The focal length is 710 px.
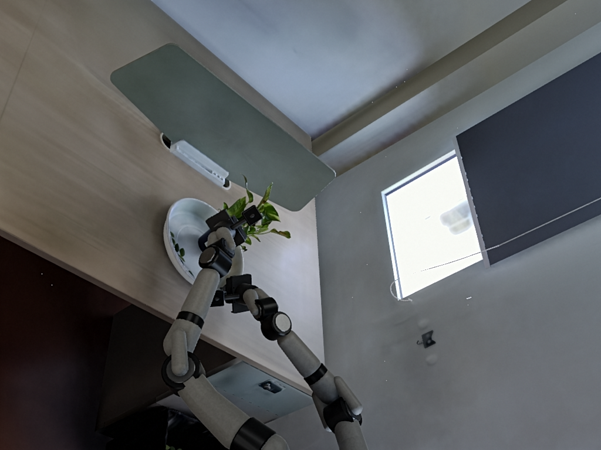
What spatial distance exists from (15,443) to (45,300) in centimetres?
50.6

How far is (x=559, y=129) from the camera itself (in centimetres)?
231.9

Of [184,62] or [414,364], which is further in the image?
[414,364]

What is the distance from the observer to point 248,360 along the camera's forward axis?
200.1 centimetres

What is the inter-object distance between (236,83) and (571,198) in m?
1.275

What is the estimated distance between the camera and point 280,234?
2.039 m

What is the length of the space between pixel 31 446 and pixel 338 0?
70.73 inches

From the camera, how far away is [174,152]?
2.145 meters

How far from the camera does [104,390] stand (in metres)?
2.418

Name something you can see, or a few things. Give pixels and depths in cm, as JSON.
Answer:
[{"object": "desk divider panel", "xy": [156, 86], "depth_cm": 199.5}, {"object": "green plant", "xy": [267, 212], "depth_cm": 206.8}]

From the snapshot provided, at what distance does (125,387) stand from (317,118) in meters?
1.323

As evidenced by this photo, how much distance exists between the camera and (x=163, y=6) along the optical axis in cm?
251.7

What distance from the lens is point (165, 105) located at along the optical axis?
6.725 feet

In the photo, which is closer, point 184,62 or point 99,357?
point 184,62

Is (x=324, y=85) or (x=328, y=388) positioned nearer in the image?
(x=328, y=388)

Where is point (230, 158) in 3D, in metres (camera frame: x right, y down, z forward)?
(-0.221, -0.210, 2.221)

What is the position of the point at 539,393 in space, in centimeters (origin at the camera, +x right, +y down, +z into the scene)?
(66.2, 46.7, 195.1)

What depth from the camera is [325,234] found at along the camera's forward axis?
9.520 feet
